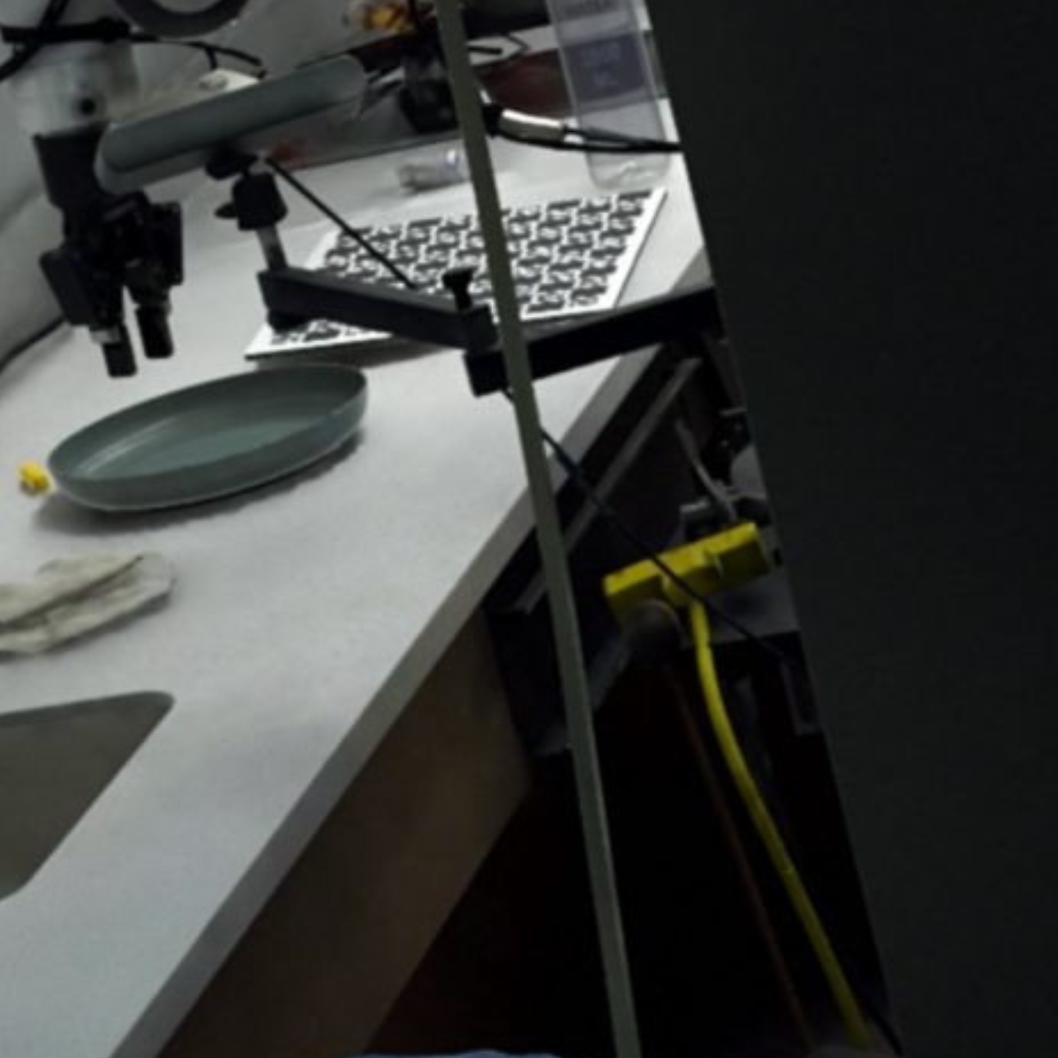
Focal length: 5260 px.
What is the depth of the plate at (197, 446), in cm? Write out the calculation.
True size: about 23.9 cm
Edges: (57, 485), (367, 396)
Size in the image = sqrt((367 - 57)^2 + (485 - 396)^2) = 323 px
Depth = focal length * true size / size in the image = 5260 * 23.9 / 323 = 389.2 cm
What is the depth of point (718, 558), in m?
3.538
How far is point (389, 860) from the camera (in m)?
3.351
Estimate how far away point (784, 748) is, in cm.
503.1
